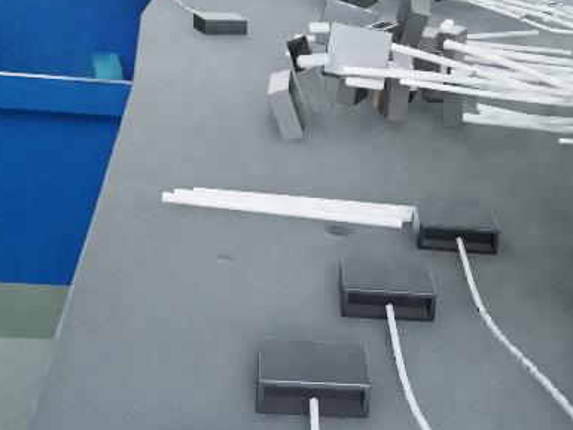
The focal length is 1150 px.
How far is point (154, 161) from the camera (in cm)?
48.8
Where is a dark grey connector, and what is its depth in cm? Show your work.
Location: (445, 222)
Edges: (412, 225), (499, 232)
Span in the image = sqrt((499 - 412)^2 + (232 - 225)^2) = 87 px
Real span ≈ 3.4 cm
Distance = focal length * real span / span in the image = 1150 * 3.4 / 87 = 44.9 cm
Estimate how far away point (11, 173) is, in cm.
92.1
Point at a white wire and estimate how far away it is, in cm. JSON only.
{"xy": [509, 347], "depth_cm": 34.7}
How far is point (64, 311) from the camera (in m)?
0.345
